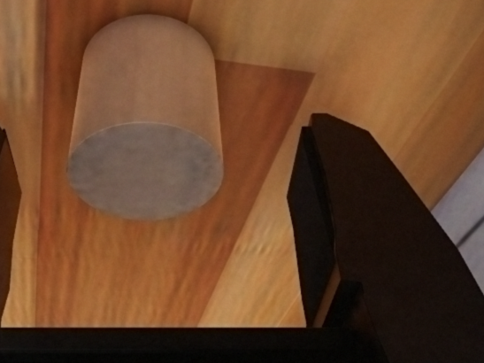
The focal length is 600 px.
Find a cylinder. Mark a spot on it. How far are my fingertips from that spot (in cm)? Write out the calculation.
Where the fingertips would meet: at (154, 150), depth ≈ 11.4 cm
Cylinder: at (139, 81), depth ≈ 10.5 cm
Forward = object depth − fingertip depth = 10.5 − 11.4 = -0.9 cm
Right of the fingertips ≈ -0.2 cm
Down from the fingertips ≈ -1.3 cm
Total distance = √(forward² + right² + down²) = √((-0.9)² + (-0.2)² + (-1.3)²) = 1.6 cm
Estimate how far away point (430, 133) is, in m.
0.145
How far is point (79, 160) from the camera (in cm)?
10.5
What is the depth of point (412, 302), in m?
0.075
